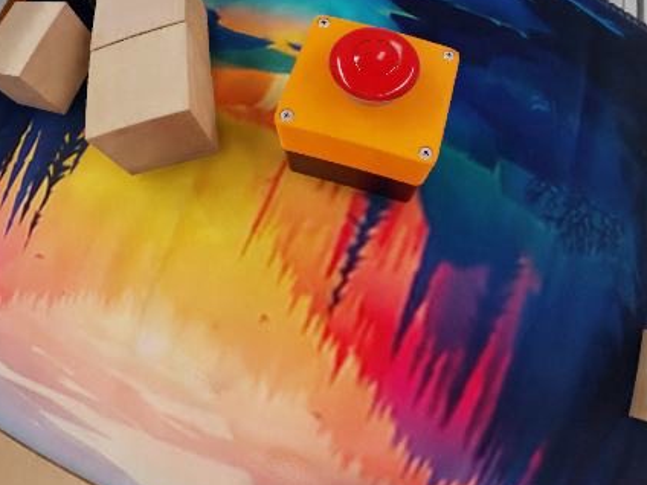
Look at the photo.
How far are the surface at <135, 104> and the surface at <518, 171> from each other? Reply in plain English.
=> That's roughly 8.7 inches.
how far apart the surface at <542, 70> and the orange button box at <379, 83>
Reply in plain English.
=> ~6.7 inches
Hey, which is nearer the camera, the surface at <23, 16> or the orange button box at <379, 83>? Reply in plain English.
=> Pretty sure it's the orange button box at <379, 83>.
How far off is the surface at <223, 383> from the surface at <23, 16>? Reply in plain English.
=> Roughly 11.0 inches in a straight line.
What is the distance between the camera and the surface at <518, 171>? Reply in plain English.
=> Somewhere near 9.5 inches.
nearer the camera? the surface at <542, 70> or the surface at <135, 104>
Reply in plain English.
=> Closer: the surface at <135, 104>
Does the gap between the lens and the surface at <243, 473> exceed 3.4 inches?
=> yes
